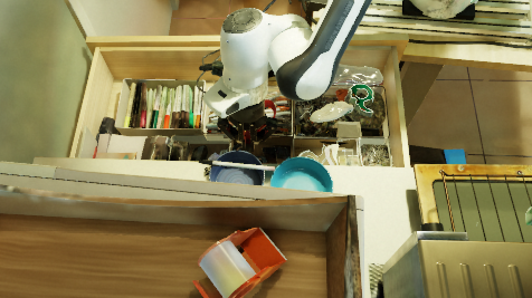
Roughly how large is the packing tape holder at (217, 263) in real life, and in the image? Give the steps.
True span ≈ 10.8 cm
Edges: (200, 292), (269, 238)
Span in pixels = √((269 - 200)² + (292 - 238)²) = 88 px
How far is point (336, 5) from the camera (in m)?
0.724
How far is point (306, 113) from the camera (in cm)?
119.6
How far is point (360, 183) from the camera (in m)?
0.926
